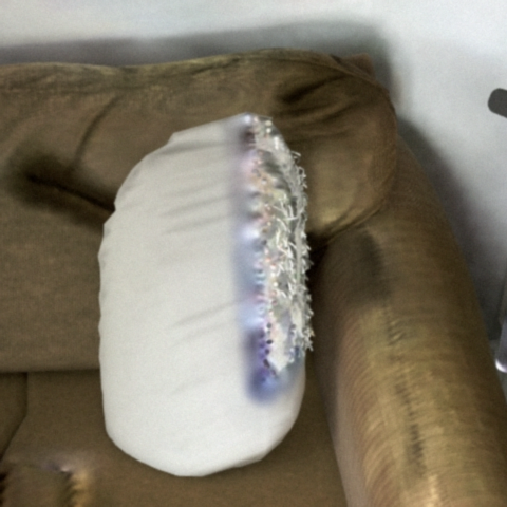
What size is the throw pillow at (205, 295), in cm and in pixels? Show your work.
Real size ~ 46.3 cm
Opposite edges: (203, 124), (208, 474)
Size in pixels = sqrt((208 - 203)**2 + (474 - 124)**2) = 350 px
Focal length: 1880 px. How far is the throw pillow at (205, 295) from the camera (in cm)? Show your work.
Distance from the camera = focal length * real size / size in pixels = 1880 * 46.3 / 350 = 248.7 cm
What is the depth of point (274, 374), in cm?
245.6
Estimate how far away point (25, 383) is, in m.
2.657
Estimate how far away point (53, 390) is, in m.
2.643
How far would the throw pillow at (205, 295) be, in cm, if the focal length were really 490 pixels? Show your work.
Distance from the camera = focal length * real size / size in pixels = 490 * 46.3 / 350 = 64.8 cm
